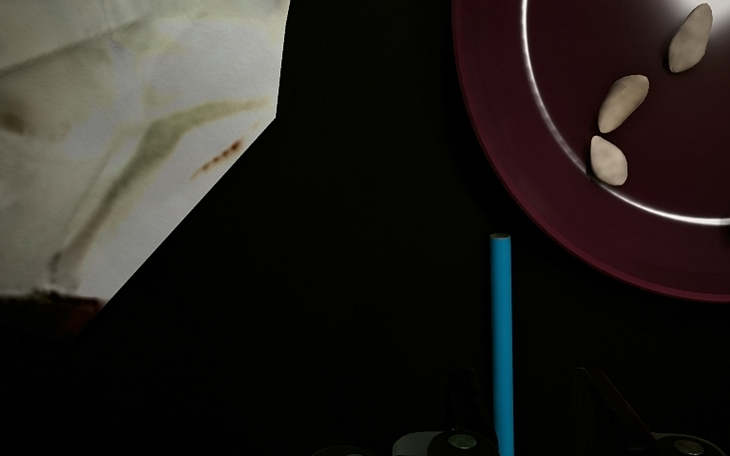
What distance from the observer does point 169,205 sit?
0.801 ft

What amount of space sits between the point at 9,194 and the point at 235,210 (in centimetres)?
7.7

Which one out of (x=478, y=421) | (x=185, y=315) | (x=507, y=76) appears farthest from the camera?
(x=185, y=315)

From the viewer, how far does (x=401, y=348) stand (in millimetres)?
259

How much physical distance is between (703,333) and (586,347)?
4.2cm

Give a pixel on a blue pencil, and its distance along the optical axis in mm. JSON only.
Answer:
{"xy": [505, 360], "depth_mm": 251}

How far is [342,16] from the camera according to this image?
231mm

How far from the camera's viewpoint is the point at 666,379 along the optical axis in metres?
0.261

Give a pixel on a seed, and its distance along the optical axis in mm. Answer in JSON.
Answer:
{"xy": [624, 104], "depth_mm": 228}

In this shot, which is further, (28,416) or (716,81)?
(28,416)

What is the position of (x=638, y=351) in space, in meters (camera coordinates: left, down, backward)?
(-0.100, 0.045, -0.258)

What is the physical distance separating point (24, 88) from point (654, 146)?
211 mm

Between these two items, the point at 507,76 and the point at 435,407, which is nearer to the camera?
the point at 507,76

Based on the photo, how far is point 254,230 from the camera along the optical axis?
0.249 m

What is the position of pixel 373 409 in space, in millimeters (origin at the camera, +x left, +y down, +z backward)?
(-3, 69, -265)

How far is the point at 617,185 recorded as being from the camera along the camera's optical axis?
0.773ft

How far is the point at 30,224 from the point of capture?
0.244 meters

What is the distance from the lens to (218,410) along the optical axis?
0.872 feet

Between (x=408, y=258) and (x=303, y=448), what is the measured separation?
85mm
